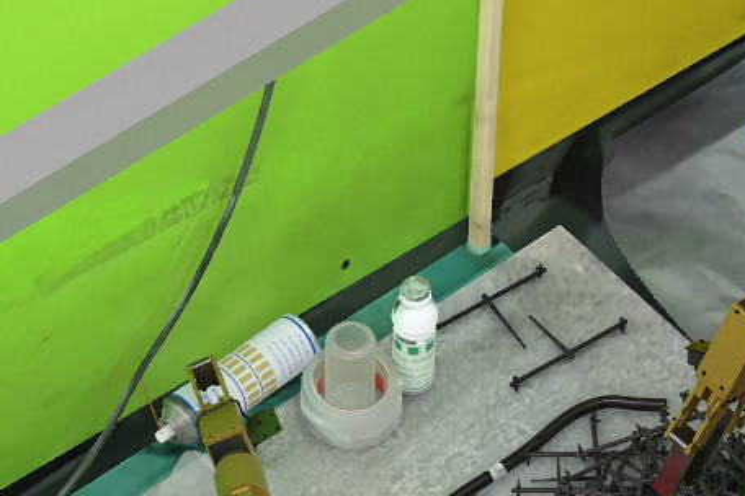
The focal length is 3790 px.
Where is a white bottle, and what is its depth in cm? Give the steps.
Pixel: (414, 369)
Endpoints: (394, 341), (434, 341)
Span in the image = 434 - 394 = 40 px
Real span ≈ 4.2 cm
Distance from the camera = focal length · real span / span in the image = 3790 · 4.2 / 40 = 397.9 cm
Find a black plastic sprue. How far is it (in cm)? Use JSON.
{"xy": [571, 353], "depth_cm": 404.9}
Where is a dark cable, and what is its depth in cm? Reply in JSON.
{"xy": [82, 469], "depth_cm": 385.6}
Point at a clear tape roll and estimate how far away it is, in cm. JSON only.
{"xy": [319, 423], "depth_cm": 395.6}
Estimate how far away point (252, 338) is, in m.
4.020
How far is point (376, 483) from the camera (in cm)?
394.5
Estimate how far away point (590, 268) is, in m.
4.146
